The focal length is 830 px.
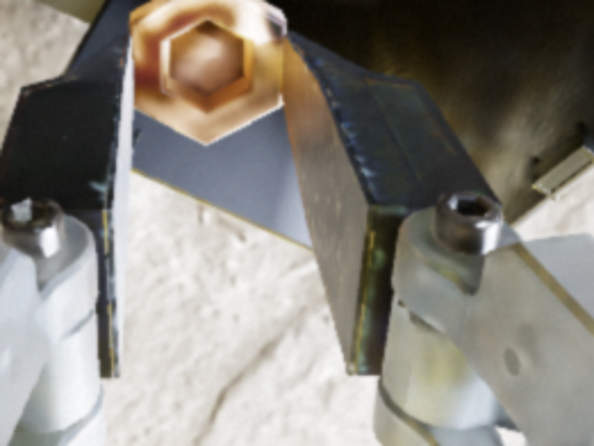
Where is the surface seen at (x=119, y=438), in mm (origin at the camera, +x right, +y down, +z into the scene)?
(-93, 110, 438)

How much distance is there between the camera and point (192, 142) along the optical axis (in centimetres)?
23.4

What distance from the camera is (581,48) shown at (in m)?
0.218

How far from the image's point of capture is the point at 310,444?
18.75 inches

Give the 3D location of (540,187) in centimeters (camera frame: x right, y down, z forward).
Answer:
(5.6, -0.9, 20.7)

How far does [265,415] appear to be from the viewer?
1.502 feet

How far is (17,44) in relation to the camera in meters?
0.327

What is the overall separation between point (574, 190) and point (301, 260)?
14.2cm

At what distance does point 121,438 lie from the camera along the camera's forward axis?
1.439 ft

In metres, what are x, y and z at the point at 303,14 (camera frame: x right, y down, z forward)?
(0.002, -0.074, 0.293)

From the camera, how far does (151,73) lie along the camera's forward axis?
0.403ft

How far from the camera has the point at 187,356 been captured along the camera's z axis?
0.426 m

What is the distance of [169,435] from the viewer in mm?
447
